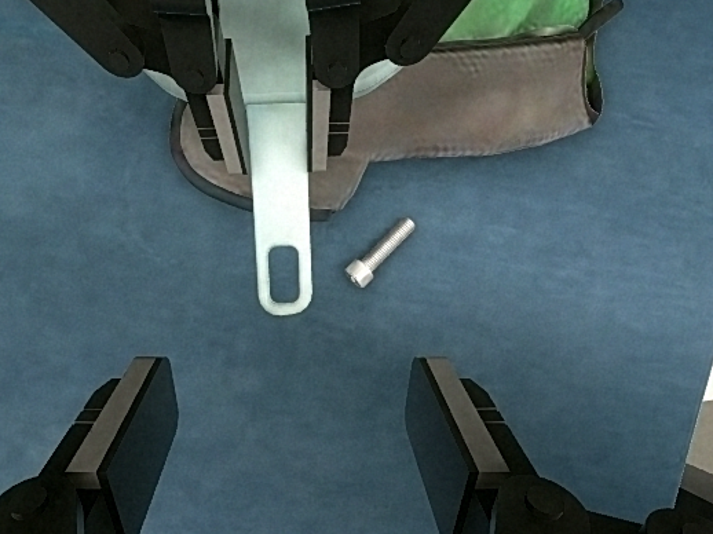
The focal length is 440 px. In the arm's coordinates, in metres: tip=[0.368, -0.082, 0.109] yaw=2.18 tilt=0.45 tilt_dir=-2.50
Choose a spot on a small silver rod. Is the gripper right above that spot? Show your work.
Small silver rod: at (397, 236)
Where the gripper would land: (300, 335)
Error right in the picture ~ 0.058 m
Error up in the picture ~ 0.061 m
Picture right, in the arm's axes = (cos(yaw), sin(yaw)) = (cos(2.18), sin(2.18)) = (-0.572, 0.820)
Picture up, in the arm's axes = (-sin(yaw), cos(yaw)) = (-0.820, -0.572)
Move = error right * picture right + error up * picture up = 0.058 * (-0.572, 0.820) + 0.061 * (-0.820, -0.572) = (-0.083, 0.013) m
Target = tip + move = (0.368, -0.082) + (-0.083, 0.013) = (0.285, -0.069) m
Distance to move = sqrt((-0.083)**2 + 0.013**2) = 0.084 m
Lined up (within 0.02 m)? 0.084 >= 0.02, so no
